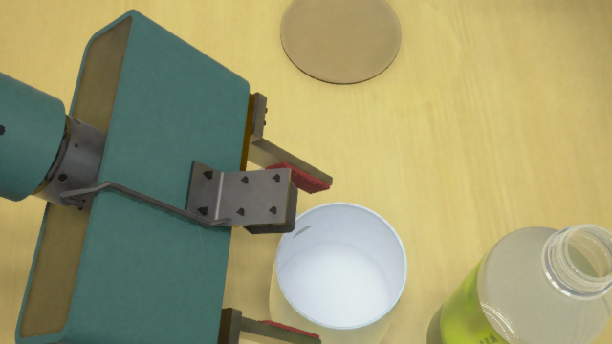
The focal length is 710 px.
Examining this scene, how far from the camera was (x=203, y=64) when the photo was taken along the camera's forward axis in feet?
1.14

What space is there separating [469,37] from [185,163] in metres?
0.34

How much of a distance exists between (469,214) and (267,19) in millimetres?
231

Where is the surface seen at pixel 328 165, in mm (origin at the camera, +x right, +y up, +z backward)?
(17, 5, -537)

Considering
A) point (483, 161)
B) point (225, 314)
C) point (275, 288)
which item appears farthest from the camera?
point (483, 161)

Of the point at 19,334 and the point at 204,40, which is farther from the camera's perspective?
the point at 204,40

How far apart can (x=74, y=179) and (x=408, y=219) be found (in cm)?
28.9

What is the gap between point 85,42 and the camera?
575mm

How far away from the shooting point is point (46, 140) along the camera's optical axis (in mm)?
275

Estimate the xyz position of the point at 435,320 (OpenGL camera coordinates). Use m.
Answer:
(0.082, -0.094, -0.448)

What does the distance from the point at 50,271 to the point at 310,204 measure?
10.08 inches

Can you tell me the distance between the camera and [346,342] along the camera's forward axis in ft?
1.38

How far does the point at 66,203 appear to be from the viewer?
0.30m

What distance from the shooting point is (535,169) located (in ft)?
1.78

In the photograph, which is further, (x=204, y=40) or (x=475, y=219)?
(x=204, y=40)

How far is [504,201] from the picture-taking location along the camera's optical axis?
0.53 metres

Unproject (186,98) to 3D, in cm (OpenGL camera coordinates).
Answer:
(-5.6, 3.5, -33.5)

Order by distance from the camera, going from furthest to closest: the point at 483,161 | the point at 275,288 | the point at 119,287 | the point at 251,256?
the point at 483,161 > the point at 251,256 > the point at 275,288 > the point at 119,287

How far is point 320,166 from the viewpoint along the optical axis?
0.54 m

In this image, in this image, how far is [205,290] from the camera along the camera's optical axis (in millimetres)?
317

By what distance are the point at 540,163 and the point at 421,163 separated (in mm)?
93

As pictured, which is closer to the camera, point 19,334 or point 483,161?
point 19,334
